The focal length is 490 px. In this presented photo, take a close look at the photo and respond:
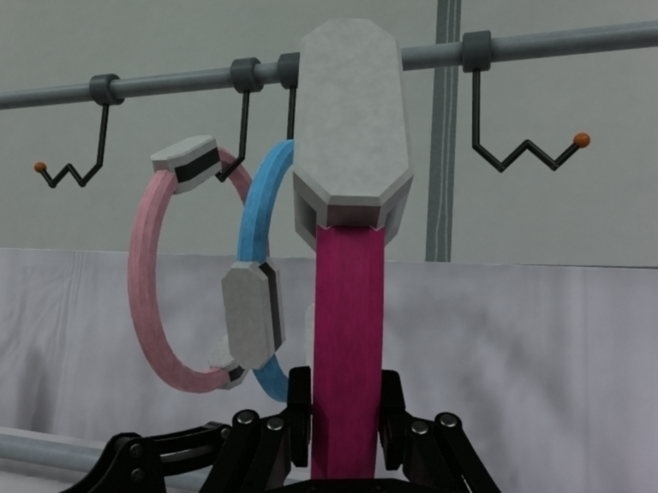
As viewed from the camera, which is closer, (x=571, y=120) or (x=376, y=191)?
(x=376, y=191)

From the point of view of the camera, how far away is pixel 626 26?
462 millimetres

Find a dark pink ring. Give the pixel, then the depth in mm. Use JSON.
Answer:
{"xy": [344, 187], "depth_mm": 145}

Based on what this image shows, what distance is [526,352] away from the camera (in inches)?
26.13

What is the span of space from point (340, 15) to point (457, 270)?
67.7 centimetres

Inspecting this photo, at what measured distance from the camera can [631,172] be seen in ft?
2.824

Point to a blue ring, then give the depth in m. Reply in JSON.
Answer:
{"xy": [249, 292], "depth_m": 0.392}

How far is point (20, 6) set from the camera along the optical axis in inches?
54.05

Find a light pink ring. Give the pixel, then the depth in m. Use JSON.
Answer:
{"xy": [204, 154], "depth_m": 0.505}

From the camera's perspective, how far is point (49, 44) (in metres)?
1.319

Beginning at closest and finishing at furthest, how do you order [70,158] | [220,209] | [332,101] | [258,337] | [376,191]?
[376,191] < [332,101] < [258,337] < [220,209] < [70,158]

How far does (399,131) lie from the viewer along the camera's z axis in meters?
0.159

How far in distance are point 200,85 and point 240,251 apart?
0.294 meters

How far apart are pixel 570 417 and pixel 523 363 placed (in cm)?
8.7

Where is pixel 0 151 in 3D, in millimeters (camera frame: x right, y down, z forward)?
(-891, -257, 1317)

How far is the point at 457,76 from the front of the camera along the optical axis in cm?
97.6

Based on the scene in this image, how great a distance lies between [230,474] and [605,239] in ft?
2.945

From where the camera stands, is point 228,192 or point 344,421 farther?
point 228,192

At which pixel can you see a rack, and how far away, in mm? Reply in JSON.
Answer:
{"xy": [285, 70], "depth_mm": 553}

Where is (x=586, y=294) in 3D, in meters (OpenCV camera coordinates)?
(0.345, 0.064, 0.650)

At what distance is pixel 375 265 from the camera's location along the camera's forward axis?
6.03 inches
